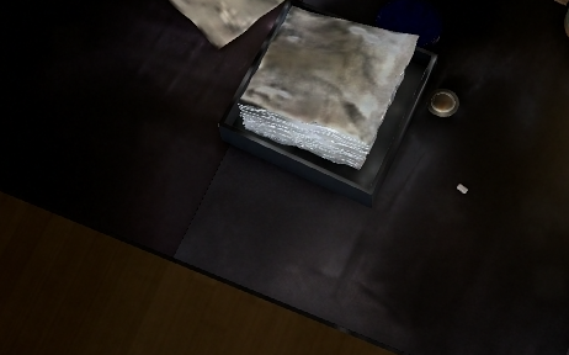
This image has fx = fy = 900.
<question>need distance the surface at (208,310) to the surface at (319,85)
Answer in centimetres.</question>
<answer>About 87 cm apart.</answer>
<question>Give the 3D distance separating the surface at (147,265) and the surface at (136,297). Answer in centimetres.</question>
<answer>Looks like 7 cm.</answer>
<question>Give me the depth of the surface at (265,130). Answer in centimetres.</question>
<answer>Close to 114 cm.</answer>
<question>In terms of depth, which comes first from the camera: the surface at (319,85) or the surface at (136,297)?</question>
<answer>Pretty sure it's the surface at (319,85).</answer>
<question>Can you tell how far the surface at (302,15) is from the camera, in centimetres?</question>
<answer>Depth: 117 cm.</answer>
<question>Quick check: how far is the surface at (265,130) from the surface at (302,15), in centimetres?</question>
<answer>That's roughly 16 cm.</answer>
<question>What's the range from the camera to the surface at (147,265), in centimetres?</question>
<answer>It's 191 cm away.</answer>
